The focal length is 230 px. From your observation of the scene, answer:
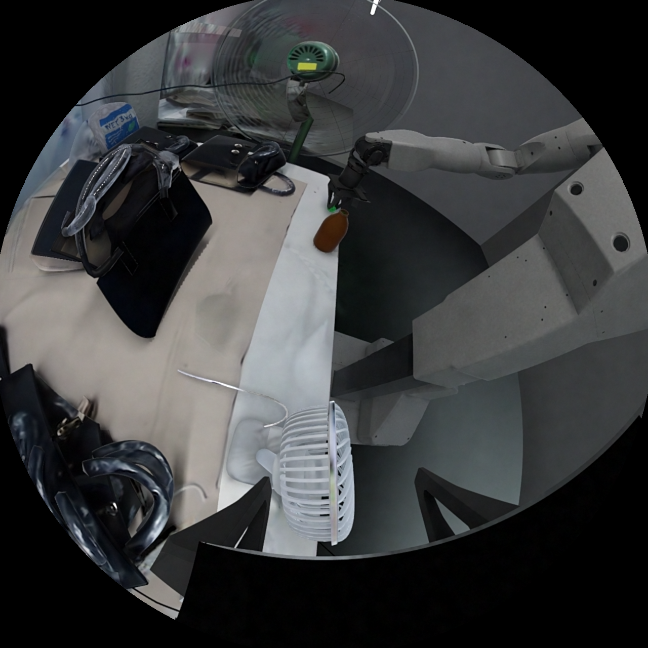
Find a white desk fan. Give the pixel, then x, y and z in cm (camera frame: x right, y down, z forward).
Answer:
(257, 442), at (-9.9, 17.7, 30.0)

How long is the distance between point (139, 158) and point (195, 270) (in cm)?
24.3

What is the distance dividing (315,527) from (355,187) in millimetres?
674

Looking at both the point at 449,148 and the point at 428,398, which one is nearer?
the point at 449,148

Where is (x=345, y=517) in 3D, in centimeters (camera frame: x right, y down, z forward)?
(1.8, 16.4, 14.4)

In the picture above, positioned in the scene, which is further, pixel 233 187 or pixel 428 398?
pixel 428 398

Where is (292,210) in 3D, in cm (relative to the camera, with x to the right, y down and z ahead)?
(-8.5, -30.7, 56.5)

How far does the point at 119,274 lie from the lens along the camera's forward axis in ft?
0.773

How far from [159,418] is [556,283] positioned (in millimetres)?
664

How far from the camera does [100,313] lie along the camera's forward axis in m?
0.276

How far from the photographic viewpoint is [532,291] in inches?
10.54

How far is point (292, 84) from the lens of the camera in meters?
0.403

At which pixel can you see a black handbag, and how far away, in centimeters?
(144, 233), 24.7 centimeters

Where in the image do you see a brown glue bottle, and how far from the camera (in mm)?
(335,224), 469 mm

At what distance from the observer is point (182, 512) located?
0.221 m

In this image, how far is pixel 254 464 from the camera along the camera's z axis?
0.930 feet

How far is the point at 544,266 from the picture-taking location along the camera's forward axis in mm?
247

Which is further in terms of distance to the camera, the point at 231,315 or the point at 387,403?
the point at 387,403

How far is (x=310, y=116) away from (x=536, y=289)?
0.786 metres

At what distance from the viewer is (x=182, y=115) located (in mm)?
587
